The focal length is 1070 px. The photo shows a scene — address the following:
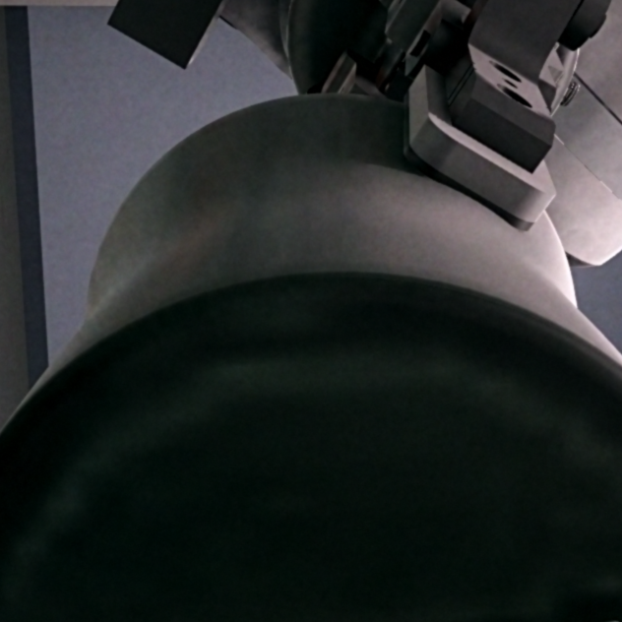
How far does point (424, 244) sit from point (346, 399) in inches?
0.82

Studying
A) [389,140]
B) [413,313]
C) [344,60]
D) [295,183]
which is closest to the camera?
[413,313]

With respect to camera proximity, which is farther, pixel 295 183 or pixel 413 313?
pixel 295 183

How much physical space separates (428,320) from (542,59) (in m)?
0.103

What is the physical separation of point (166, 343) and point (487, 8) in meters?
0.110

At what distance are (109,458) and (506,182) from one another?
0.076 metres

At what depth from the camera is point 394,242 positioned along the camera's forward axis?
0.108 m

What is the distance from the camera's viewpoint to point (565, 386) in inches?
3.85

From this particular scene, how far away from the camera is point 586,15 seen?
184 mm

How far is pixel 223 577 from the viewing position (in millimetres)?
104

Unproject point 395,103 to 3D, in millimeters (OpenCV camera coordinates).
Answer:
(14, -35, 182)

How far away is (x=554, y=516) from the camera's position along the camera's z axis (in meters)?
0.102

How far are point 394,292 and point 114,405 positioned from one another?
2.8cm

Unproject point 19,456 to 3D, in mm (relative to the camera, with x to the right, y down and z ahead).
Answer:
(-27, 14, 100)

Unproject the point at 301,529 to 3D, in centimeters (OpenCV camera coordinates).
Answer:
(-0.1, 2.1, 10.3)

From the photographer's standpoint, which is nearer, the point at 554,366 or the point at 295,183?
the point at 554,366

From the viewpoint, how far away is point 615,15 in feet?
1.211

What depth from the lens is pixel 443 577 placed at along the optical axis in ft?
0.342

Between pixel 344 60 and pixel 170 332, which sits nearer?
pixel 170 332

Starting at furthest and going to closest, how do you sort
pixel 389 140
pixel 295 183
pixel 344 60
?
pixel 344 60, pixel 389 140, pixel 295 183

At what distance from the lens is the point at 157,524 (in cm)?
10.3

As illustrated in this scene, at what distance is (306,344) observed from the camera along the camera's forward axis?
3.80 inches

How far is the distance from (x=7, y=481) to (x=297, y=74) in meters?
0.192
